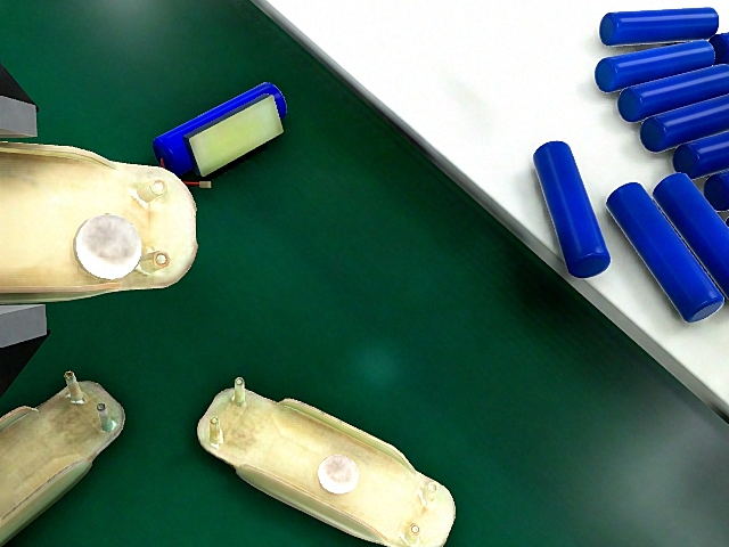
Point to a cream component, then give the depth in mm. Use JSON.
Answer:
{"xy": [238, 427], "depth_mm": 292}

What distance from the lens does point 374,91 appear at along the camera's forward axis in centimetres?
40.1

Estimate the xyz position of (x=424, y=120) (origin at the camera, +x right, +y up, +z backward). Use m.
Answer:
(0.030, 0.076, -0.393)

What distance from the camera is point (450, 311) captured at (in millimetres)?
340

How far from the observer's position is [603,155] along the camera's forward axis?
1.297ft

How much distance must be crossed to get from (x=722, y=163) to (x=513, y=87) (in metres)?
0.11

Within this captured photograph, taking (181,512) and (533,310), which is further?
(533,310)

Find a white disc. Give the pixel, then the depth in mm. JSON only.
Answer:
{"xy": [106, 246], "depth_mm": 178}

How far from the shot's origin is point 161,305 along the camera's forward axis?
0.32 m

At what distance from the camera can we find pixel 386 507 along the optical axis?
282 mm

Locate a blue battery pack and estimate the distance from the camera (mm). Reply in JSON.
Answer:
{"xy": [256, 125], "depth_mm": 365}

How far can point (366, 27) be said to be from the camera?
430 mm

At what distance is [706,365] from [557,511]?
9.4 centimetres

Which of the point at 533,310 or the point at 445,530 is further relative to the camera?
the point at 533,310

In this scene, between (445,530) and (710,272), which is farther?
(710,272)

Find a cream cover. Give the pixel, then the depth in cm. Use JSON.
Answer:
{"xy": [65, 188], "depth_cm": 17.6}

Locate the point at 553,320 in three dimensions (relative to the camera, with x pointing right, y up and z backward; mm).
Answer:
(82, -21, -344)

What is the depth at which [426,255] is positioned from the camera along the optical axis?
356mm

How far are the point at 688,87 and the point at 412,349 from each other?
0.21 metres

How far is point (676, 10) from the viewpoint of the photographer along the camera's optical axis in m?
0.45

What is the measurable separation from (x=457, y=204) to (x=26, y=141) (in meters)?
0.20
